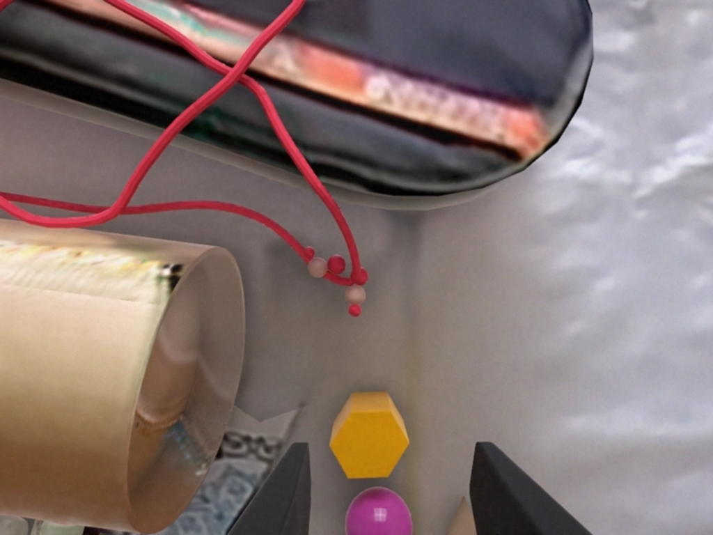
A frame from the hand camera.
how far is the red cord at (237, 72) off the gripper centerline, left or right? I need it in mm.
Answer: left: 29 millimeters
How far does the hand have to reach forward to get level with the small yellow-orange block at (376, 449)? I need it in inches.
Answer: 1.0 inches
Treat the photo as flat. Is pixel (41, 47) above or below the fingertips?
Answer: above
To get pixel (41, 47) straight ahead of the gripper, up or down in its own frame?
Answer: up
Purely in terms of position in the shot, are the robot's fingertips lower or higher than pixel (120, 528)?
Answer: higher
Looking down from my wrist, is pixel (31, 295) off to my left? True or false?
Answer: true
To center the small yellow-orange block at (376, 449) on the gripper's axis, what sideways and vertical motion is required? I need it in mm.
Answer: left: 1 millimeter, down: 22 millimeters
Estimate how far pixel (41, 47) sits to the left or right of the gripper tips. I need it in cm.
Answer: left: 6.7 centimeters
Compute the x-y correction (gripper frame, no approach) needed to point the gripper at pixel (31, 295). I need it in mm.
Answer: left: 66 millimeters, then up: 35 millimeters
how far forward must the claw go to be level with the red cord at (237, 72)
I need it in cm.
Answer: 2.3 centimeters
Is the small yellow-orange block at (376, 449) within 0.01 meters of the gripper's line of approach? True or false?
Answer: false
